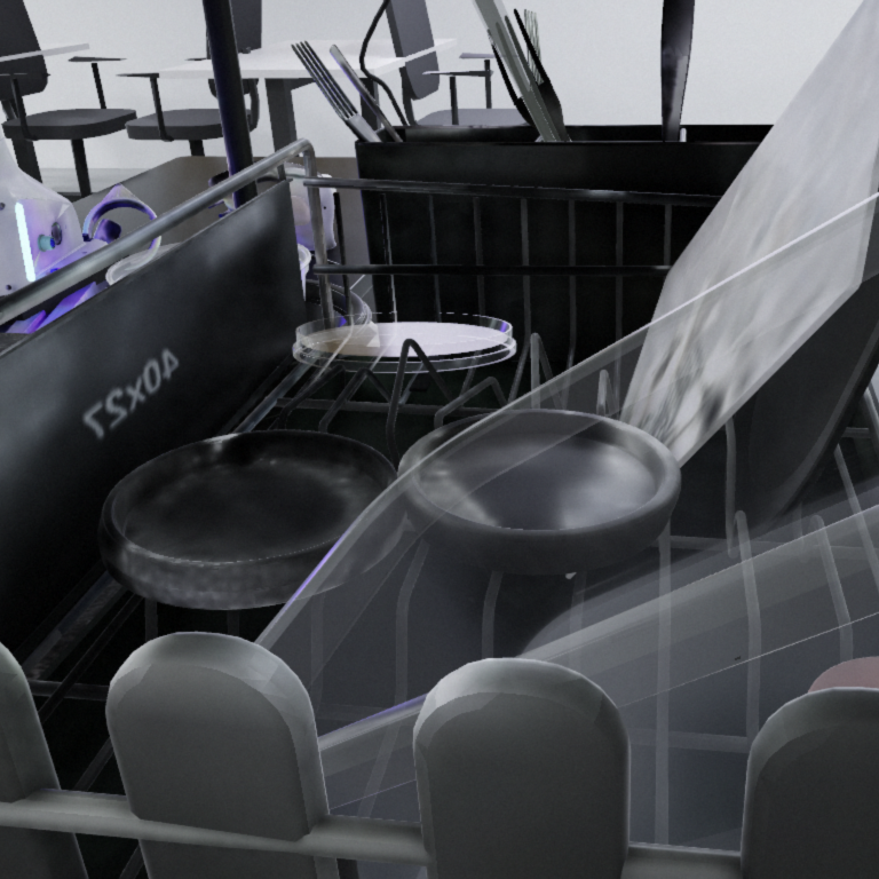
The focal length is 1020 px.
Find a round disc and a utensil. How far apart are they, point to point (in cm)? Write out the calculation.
Round disc: pixel (389, 331), depth ~ 49.6 cm
Utensil: pixel (488, 15), depth ~ 48.3 cm
Gap across the image ~ 15.6 cm
Depth gap = 49.6 - 48.3 = 1.3 cm
Straight-line distance = sqrt(gap across the image**2 + depth gap**2) = sqrt(15.6**2 + 1.3**2) = 15.7 cm
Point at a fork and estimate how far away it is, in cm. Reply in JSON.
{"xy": [357, 131], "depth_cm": 50.3}
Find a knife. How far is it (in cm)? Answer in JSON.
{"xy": [679, 70], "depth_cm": 46.5}
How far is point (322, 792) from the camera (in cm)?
13.7
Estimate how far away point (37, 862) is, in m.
0.146
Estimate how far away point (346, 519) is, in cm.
30.0
